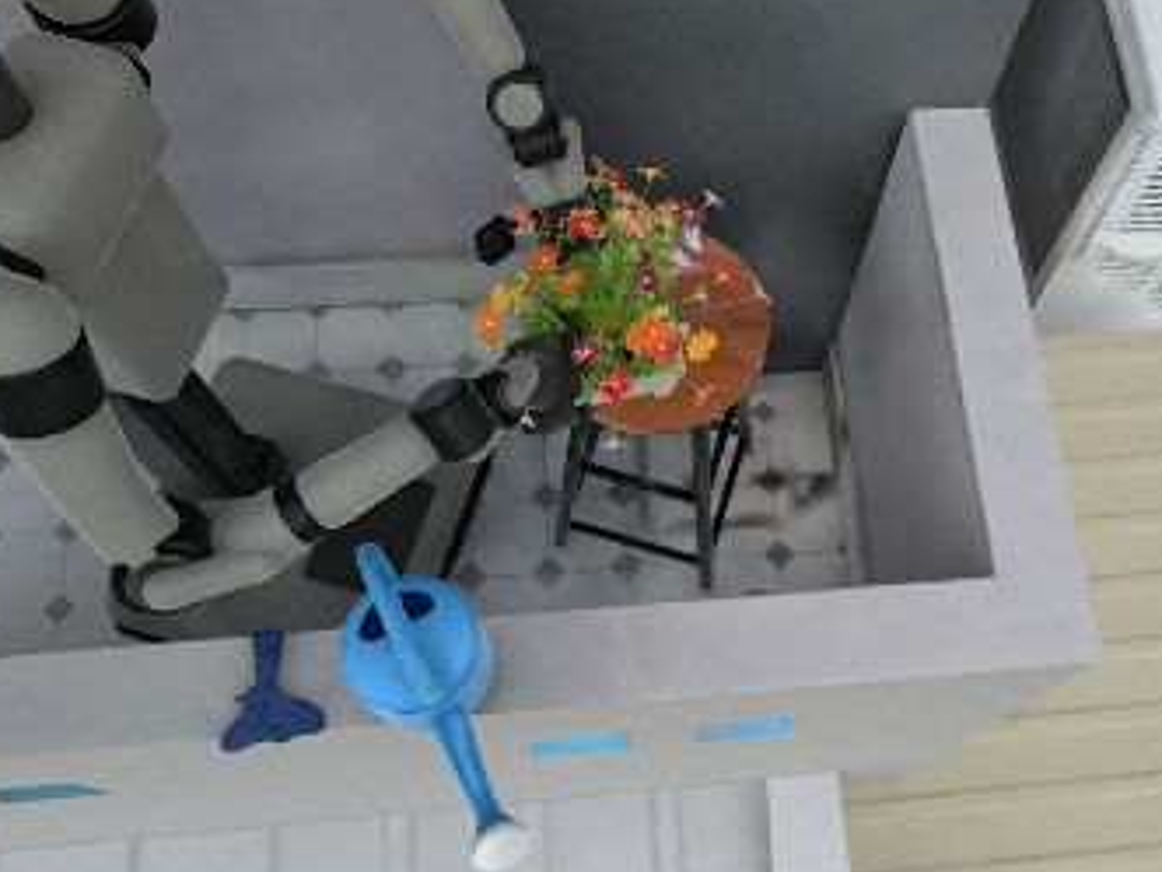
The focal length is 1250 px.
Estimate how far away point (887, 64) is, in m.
1.540
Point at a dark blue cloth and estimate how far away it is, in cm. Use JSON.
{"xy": [309, 719], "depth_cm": 126.6}
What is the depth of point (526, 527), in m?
2.216
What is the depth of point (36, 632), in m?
2.085
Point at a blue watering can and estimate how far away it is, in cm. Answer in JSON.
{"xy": [404, 653], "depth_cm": 112.5}
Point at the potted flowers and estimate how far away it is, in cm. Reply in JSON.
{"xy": [635, 334], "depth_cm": 131.4}
